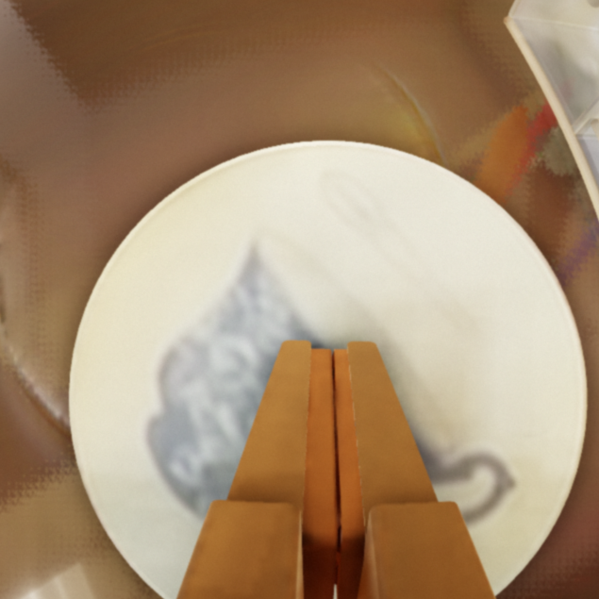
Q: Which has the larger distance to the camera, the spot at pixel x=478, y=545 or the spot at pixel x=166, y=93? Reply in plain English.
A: Looks like the spot at pixel x=166, y=93.
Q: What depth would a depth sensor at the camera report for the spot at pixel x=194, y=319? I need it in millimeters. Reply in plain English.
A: About 75 mm.
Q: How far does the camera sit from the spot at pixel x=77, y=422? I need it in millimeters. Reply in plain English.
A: The depth is 72 mm.
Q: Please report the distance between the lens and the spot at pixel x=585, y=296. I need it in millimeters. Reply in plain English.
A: 79 mm from the camera.
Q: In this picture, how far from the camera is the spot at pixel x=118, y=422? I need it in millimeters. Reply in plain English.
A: Its depth is about 71 mm.
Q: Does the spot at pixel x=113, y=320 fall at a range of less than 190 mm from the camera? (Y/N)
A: Y
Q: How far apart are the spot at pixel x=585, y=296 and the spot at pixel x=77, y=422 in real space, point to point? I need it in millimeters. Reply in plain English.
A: Just about 106 mm.
